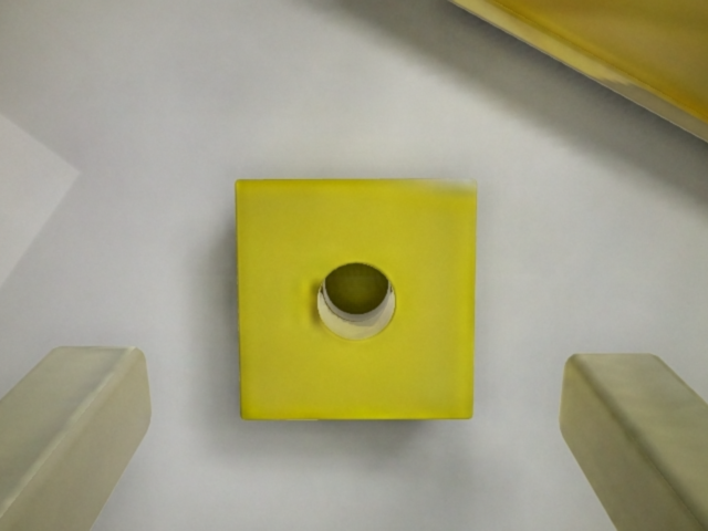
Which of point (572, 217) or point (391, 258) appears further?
point (572, 217)

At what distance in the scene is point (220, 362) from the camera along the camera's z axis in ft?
0.548

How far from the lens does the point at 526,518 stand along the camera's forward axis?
0.172 m

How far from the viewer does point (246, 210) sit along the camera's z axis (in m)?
0.132

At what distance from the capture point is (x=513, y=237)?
163mm

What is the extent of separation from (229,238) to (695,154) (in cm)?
11.9

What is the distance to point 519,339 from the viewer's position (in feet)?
0.546

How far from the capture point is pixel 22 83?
15.9 centimetres

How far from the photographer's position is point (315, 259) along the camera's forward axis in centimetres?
13.3

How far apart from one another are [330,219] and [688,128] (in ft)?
0.292

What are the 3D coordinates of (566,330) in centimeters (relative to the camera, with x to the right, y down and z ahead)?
(5.5, 1.7, 16.6)

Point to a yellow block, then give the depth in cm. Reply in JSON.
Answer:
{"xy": [397, 363], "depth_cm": 13.6}

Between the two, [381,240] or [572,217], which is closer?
[381,240]

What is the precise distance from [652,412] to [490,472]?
0.080 meters

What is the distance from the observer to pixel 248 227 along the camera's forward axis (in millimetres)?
133

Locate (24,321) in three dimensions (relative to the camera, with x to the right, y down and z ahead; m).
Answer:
(-0.085, 0.014, 0.166)

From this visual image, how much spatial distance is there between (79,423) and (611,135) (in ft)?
0.444
